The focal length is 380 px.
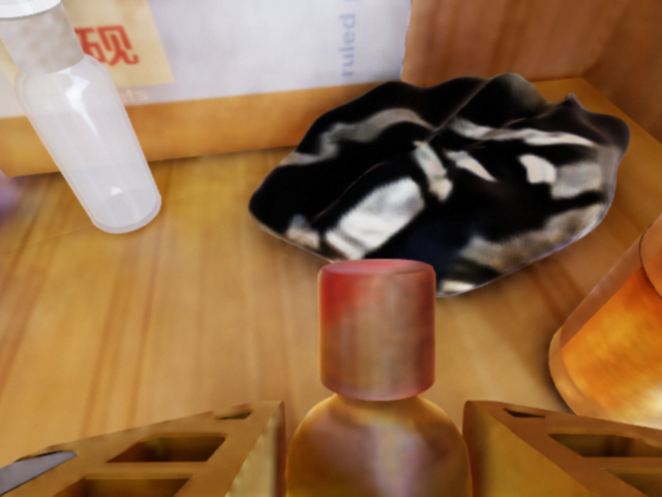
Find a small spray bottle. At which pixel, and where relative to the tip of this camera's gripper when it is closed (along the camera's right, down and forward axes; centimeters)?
(108,184), offset (-9.2, -5.7, 7.3)

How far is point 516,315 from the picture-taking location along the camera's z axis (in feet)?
0.446

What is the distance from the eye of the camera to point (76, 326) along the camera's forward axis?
14.0 centimetres

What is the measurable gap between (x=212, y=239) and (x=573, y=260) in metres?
0.149

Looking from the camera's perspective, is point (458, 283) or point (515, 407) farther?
point (458, 283)

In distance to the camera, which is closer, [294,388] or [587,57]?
[294,388]

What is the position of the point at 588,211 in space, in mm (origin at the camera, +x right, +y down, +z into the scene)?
(92, -13, 132)

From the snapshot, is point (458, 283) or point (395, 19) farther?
point (395, 19)

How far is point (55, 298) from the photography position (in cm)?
14.7

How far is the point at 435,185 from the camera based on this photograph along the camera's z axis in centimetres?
13.7

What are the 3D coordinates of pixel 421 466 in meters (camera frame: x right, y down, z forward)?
(0.013, 0.031, 0.054)

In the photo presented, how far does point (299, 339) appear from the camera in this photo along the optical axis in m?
0.133

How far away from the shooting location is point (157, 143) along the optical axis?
191mm

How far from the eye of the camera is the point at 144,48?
0.511ft

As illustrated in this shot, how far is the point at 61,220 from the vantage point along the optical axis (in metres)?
0.174

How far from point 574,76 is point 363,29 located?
169 millimetres

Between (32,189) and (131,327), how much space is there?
0.339 feet

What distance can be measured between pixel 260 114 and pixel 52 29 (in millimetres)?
87
